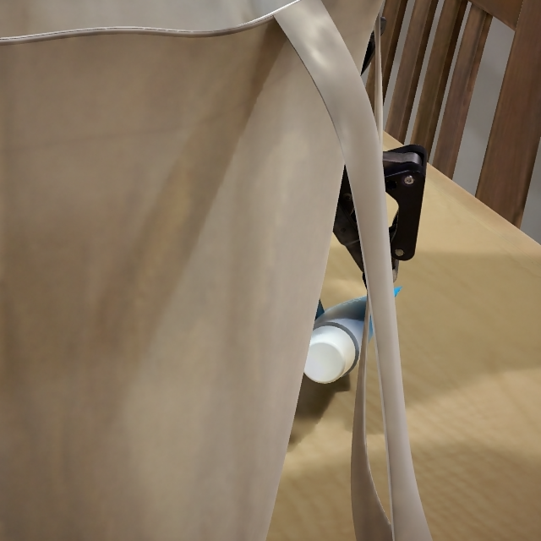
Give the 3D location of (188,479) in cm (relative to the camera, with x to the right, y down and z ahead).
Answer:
(-2.2, 5.7, 43.8)

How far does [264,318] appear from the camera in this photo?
17.72 inches

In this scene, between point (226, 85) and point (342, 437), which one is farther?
point (342, 437)

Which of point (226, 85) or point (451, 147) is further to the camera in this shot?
point (451, 147)

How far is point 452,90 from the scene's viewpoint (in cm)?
153.8

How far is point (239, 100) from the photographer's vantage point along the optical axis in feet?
1.333

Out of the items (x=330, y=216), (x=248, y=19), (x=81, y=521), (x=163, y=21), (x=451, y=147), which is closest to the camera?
(x=81, y=521)

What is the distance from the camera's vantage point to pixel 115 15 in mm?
626

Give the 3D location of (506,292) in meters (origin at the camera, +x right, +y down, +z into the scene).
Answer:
(0.153, 0.014, 1.049)

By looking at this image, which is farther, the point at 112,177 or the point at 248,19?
the point at 248,19

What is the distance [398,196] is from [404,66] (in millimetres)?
772

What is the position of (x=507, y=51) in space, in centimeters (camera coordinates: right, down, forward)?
(29.0, -26.8, 198.4)

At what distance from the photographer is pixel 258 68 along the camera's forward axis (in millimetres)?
407

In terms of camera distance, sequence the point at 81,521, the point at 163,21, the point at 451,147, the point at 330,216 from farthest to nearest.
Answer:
the point at 451,147 > the point at 163,21 > the point at 330,216 > the point at 81,521

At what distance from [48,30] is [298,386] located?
207 millimetres

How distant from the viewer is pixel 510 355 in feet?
3.181

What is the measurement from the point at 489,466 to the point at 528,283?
0.234m

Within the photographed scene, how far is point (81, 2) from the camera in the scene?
24.81 inches

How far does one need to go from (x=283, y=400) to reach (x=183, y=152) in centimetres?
11.5

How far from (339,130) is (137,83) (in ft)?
0.164

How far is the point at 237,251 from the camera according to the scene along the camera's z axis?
1.404 feet

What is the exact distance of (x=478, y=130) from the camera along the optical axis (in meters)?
2.013

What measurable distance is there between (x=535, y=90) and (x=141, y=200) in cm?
106.8
